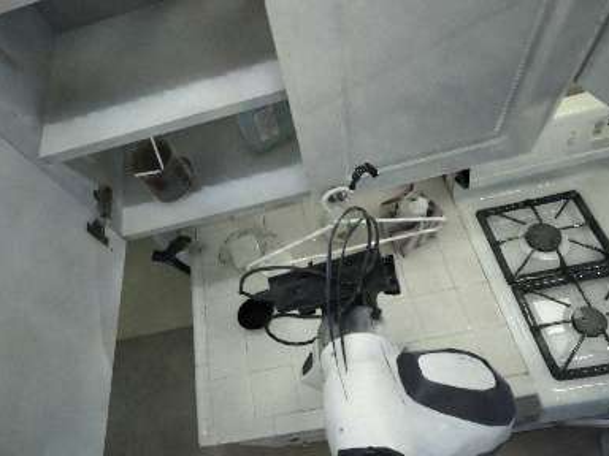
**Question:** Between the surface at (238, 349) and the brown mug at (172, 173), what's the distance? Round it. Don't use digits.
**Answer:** Fifty-seven centimetres.

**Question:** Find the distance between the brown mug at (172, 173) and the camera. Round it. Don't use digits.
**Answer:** Seventy-one centimetres.

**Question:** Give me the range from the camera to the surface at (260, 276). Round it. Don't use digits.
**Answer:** One hundred nineteen centimetres.

